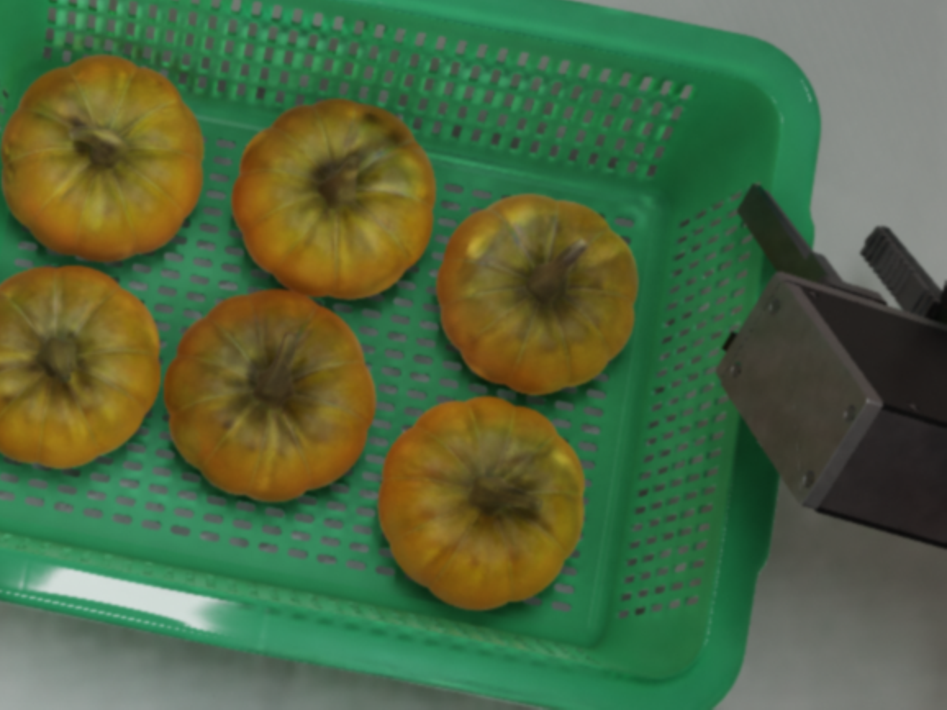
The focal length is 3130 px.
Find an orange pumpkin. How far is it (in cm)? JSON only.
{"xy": [138, 169], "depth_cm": 121.5}
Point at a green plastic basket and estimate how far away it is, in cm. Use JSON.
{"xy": [706, 151], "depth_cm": 122.3}
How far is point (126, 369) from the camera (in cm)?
119.4
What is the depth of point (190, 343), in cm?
120.7
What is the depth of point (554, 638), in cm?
122.5
